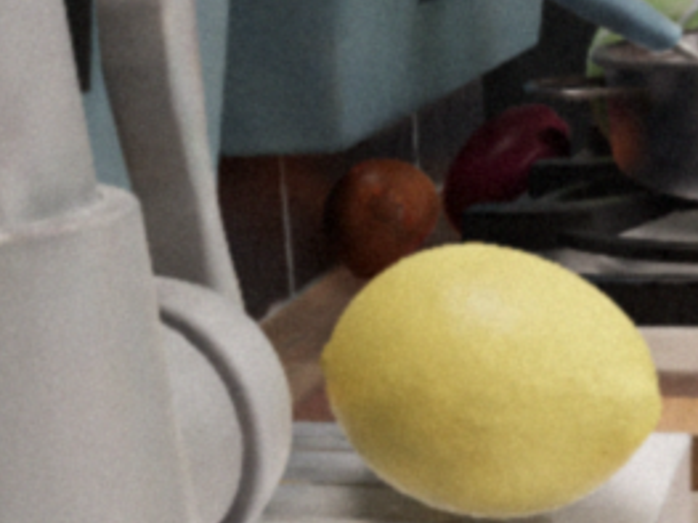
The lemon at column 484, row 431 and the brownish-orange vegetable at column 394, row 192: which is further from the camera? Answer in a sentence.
Depth comparison of the lemon at column 484, row 431 and the brownish-orange vegetable at column 394, row 192: the farther is the brownish-orange vegetable.
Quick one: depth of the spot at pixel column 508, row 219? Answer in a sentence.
The spot at pixel column 508, row 219 is at a depth of 37.3 centimeters.
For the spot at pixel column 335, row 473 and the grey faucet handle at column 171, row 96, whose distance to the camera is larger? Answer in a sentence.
Of the spot at pixel column 335, row 473 and the grey faucet handle at column 171, row 96, the more remote from the camera is the spot at pixel column 335, row 473.
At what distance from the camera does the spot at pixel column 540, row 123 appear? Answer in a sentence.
The image puts the spot at pixel column 540, row 123 at a depth of 48.2 centimeters.
